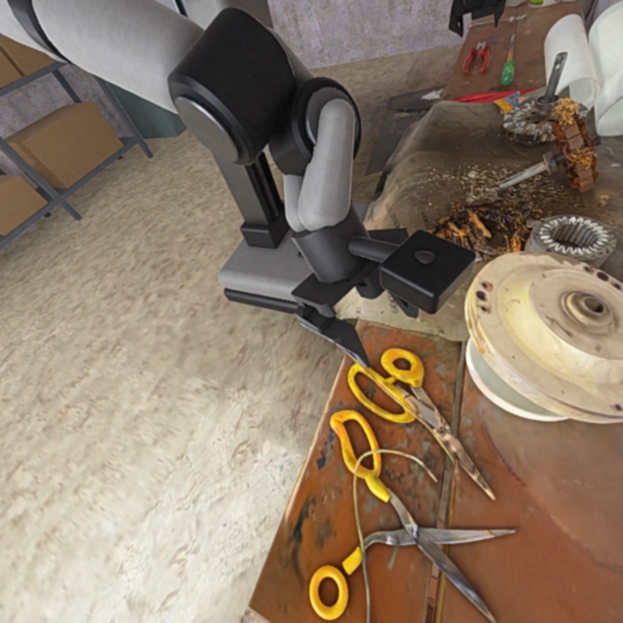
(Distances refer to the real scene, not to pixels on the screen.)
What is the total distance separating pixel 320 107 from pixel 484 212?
414 millimetres

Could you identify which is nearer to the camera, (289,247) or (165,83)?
(165,83)

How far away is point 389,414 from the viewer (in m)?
0.337

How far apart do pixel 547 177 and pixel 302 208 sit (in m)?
0.559

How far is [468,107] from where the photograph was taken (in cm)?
72.9

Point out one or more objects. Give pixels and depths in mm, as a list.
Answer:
- open yellow handled scissors (402, 538): 273 mm
- cream fan motor casing (544, 304): 294 mm

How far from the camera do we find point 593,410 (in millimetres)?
258

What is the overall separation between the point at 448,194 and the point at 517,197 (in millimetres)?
112

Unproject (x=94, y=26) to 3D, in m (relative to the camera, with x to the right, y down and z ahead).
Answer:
(-0.135, -0.178, 0.180)

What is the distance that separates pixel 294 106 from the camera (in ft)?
0.610

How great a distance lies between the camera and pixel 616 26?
1.943ft

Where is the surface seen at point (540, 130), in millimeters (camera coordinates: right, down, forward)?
(422, -334, 532)

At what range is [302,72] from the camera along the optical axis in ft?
0.632

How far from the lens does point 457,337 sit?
38.4 centimetres

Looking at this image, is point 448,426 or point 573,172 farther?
point 573,172

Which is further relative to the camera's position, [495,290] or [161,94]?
[495,290]

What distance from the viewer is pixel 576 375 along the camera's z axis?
27.2cm

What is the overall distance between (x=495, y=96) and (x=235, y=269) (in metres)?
0.883
